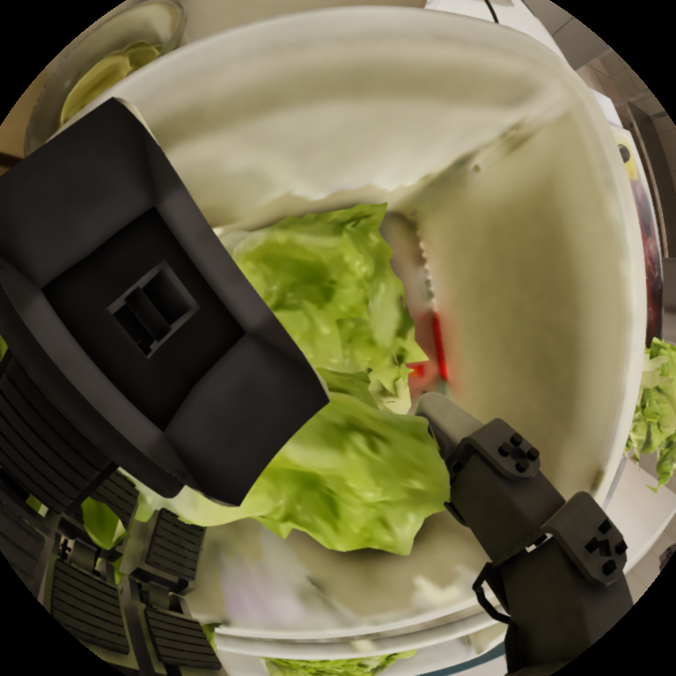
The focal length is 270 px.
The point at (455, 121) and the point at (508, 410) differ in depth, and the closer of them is the point at (455, 121).
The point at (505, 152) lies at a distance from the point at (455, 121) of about 2.0cm.
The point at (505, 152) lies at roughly 6.1cm from the camera.
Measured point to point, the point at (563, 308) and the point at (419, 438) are 6.1cm apart.
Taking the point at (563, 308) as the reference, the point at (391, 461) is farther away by 2.3cm.
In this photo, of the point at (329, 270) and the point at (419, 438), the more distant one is the point at (329, 270).
